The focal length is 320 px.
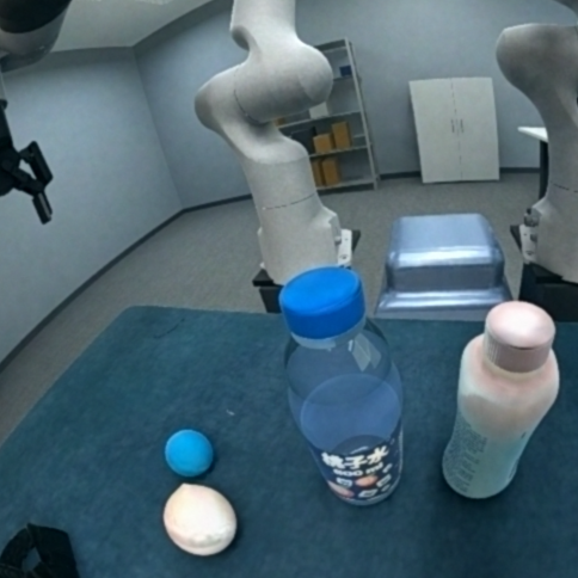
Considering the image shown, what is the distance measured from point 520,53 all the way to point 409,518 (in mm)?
549

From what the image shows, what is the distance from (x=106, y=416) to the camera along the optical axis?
40.2 cm

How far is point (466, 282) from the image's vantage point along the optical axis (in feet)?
1.580

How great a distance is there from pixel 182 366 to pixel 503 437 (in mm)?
430

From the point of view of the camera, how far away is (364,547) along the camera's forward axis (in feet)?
0.632

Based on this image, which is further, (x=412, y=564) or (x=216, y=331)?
(x=216, y=331)

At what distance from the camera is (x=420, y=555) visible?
17.1cm

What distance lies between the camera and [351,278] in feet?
0.478

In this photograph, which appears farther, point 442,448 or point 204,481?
point 204,481

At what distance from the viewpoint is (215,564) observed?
0.204m

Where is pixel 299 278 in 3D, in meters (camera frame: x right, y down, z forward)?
(0.005, -0.005, 0.159)

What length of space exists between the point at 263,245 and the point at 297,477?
414 mm

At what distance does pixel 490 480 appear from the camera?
173 millimetres

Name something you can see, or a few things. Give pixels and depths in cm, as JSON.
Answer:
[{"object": "blue ball", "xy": [183, 454], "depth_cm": 27.4}, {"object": "pale round toy", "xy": [201, 530], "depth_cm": 19.1}, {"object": "clear drink bottle", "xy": [340, 369], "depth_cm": 14.3}, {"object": "black strap", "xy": [56, 541], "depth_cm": 20.5}]

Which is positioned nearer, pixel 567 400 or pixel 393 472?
pixel 393 472

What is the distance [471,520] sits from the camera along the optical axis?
7.11 inches

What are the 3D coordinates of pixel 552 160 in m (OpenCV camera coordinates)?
(0.380, -0.194, 0.329)

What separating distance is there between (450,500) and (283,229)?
0.446 meters
